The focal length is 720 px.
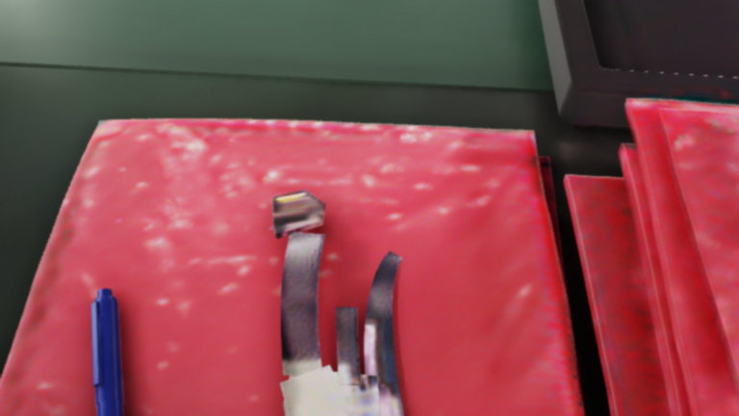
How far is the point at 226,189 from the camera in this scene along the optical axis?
29.1 centimetres

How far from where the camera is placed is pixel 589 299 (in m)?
0.263

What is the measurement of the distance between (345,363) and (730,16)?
11.59 inches

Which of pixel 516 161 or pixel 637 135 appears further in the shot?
pixel 516 161

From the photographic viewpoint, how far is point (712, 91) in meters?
0.311

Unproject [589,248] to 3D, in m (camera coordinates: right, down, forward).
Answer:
(0.084, 0.016, 0.272)

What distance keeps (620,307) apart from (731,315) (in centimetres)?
3.8

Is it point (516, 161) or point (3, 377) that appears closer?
point (3, 377)

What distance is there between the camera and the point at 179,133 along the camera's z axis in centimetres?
31.0

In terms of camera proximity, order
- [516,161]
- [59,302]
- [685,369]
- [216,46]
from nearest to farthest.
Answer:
[685,369] → [59,302] → [516,161] → [216,46]

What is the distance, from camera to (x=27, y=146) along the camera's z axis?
322 millimetres

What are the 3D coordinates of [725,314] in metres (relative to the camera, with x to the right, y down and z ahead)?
(0.113, 0.034, 0.228)

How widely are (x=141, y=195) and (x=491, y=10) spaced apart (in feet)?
0.737

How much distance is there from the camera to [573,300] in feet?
0.911

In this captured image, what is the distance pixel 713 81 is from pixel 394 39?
159 millimetres

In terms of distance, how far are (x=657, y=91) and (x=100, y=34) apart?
0.281 metres

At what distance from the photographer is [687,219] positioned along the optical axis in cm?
25.6

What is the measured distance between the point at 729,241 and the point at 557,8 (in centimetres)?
15.1

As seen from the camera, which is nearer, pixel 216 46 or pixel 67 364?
pixel 67 364

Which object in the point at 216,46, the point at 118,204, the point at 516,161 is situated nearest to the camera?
the point at 118,204

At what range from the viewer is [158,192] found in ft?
0.948

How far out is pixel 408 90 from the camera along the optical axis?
352 mm

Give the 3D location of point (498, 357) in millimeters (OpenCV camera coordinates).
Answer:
(45, 52, 248)
